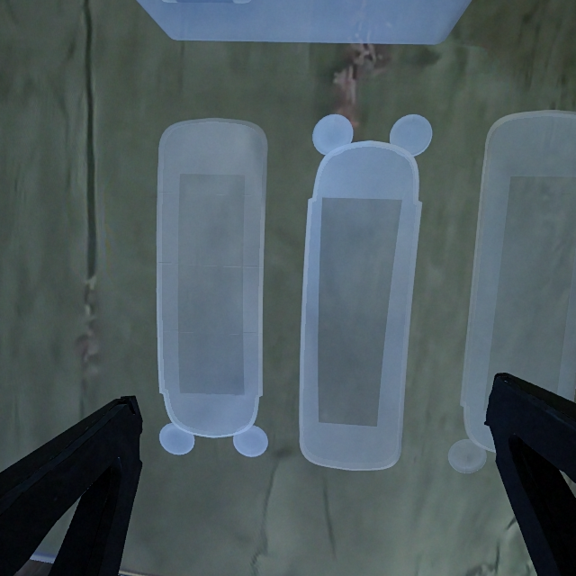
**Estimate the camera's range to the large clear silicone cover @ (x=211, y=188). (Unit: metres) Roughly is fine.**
0.23

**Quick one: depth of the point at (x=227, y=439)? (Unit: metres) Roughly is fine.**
0.26

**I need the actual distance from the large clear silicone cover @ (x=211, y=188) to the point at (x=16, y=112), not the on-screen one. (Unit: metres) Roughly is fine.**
0.13

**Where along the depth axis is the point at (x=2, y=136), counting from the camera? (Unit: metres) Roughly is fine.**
0.25

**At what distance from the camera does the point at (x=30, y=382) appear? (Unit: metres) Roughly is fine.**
0.27

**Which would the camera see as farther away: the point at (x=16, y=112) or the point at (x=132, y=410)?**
point at (x=16, y=112)

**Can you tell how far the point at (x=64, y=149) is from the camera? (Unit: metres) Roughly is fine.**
0.24

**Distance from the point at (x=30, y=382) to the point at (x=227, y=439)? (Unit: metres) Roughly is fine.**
0.14

